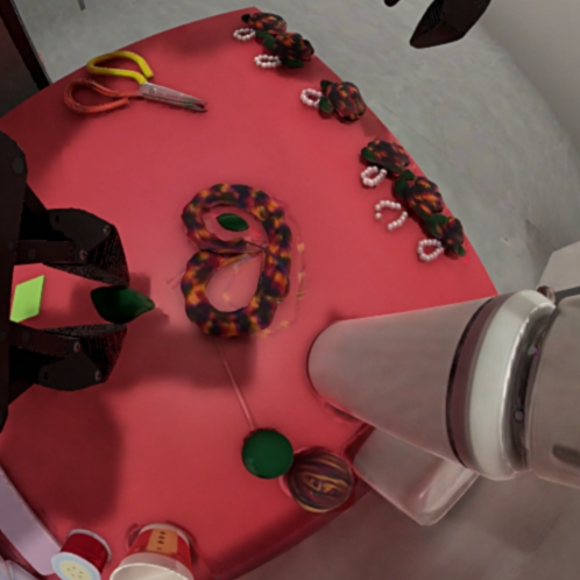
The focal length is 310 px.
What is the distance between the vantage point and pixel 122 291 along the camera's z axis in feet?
0.569

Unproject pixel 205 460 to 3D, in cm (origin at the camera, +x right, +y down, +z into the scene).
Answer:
(-7.3, 15.7, 24.5)

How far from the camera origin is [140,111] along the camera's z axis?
276 mm

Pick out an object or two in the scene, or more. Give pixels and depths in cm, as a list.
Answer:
- green leaf (125, 309): 17.3 cm
- red thread spool (77, 561): 15.1 cm
- white bottle (464, 386): 9.7 cm
- green ball (271, 450): 22.4 cm

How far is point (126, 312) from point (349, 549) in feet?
0.904

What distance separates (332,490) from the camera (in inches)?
8.43

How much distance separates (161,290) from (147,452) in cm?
15.2

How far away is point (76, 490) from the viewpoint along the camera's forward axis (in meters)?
0.204

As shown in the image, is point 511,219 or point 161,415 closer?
point 161,415

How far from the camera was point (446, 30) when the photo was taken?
159mm

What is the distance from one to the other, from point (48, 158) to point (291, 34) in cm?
34.7

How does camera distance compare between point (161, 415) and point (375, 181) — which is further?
point (375, 181)

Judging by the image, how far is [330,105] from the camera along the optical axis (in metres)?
0.319

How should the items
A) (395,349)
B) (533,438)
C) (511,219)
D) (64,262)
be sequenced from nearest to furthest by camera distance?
(533,438) → (64,262) → (395,349) → (511,219)

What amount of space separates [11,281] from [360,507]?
0.341 metres

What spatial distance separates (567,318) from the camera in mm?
72

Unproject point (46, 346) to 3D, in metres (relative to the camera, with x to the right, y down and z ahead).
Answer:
(-0.089, 0.023, 0.087)

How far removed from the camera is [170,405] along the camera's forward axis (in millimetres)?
245
